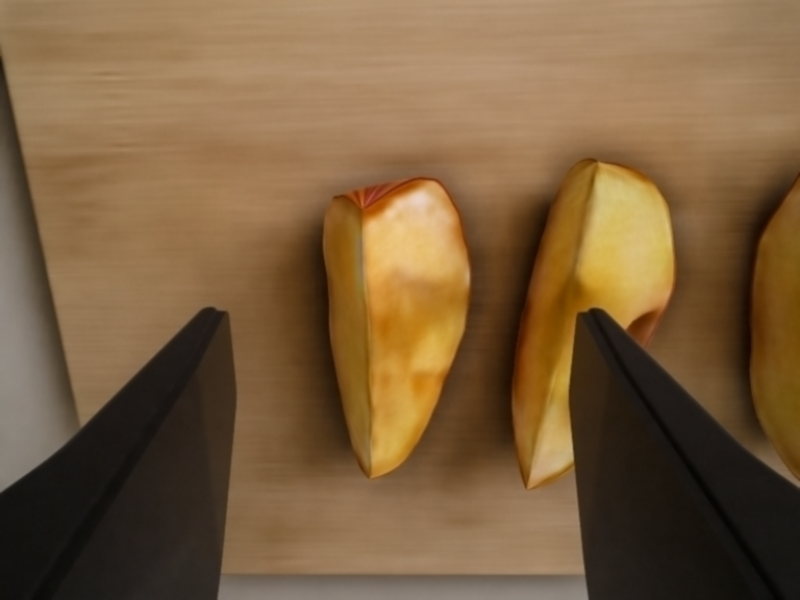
**Question:** up/down in my cam frame to face pixel x=760, y=370
**Answer:** down

**Question:** what's the in-plane offset to pixel x=103, y=156 from the tool tip's line
(in centimetres) A rough figure will do.
**Answer:** 6 to the left / 1 up

**Question:** distance left right from fingers to pixel x=760, y=370 in centimetres? A rough figure will do.
**Answer:** 7 to the right

**Question:** Euclidean distance, fingertips → the apple slice at x=413, y=321 in centimetres? A rough figure will do.
**Answer:** 5

**Question:** How far away does pixel x=103, y=156 sit from the point where this was shot in centimetres? A rough figure will do.
**Answer:** 14

**Question:** to reach pixel x=65, y=244 do the jaws go right? Answer yes or no.
**Answer:** No

